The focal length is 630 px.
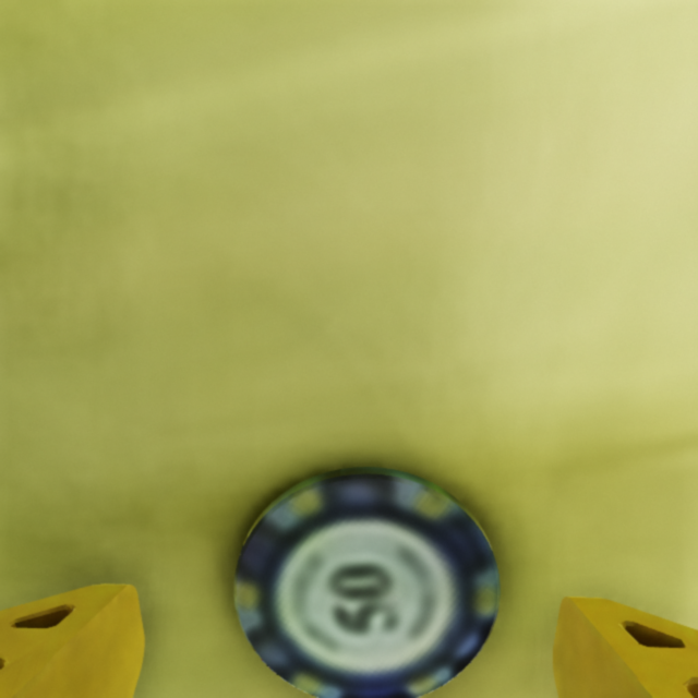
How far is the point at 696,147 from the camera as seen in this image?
8.1 centimetres

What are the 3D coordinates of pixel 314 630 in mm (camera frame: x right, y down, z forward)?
(-5, 43, 96)

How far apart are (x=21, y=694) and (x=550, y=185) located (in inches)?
3.25

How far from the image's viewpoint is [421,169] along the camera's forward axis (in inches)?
3.25

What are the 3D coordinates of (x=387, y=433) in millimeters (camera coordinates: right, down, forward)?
(6, 12, 92)

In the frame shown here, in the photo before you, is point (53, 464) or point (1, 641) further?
point (53, 464)

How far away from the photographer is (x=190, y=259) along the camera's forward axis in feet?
0.28

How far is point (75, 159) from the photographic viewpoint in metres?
0.08

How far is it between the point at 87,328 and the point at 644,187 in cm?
7.8

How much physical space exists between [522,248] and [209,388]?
48 mm

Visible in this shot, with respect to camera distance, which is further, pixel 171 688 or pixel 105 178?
pixel 171 688

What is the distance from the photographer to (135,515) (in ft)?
0.31

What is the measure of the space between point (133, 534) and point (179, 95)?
0.06 meters

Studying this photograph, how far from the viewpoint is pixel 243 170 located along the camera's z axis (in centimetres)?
8.3

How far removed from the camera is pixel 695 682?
0.210 feet

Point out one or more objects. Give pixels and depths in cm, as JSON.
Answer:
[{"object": "poker chip", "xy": [375, 549], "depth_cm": 9.2}]

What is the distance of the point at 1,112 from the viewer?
0.08 m
